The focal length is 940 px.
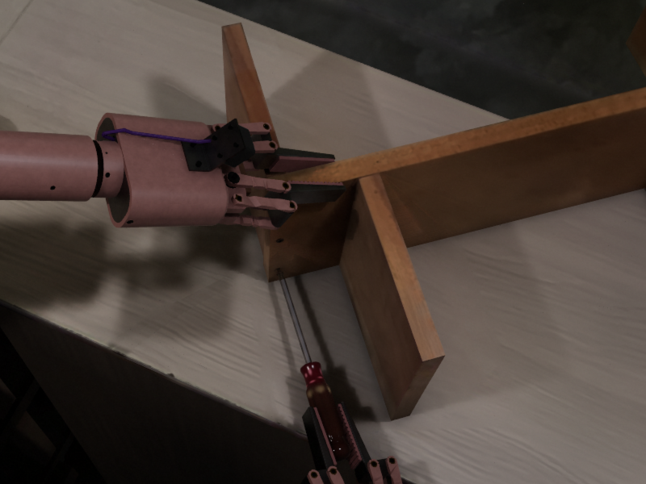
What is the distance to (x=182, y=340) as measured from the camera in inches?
35.81

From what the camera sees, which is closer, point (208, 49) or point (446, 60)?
point (208, 49)

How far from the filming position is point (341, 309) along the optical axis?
934 mm

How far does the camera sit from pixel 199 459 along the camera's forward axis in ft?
3.905

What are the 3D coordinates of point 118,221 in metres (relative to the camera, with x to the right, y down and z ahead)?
(-0.149, -0.015, 0.680)

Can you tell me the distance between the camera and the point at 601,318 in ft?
3.108

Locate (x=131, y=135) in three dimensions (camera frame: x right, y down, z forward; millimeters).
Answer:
(-141, -79, 685)

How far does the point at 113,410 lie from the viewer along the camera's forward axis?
1155 mm

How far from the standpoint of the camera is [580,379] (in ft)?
3.010

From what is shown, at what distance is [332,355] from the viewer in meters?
0.912

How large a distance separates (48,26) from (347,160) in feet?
1.511

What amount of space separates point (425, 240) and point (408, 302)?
225 millimetres

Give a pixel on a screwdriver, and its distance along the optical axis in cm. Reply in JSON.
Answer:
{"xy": [334, 434], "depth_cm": 82.8}

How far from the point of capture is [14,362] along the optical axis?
1.598 meters

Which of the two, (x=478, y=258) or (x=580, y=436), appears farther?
(x=478, y=258)

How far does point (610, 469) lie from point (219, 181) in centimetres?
46.5

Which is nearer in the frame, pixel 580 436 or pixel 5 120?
pixel 580 436

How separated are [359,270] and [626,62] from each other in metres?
1.895
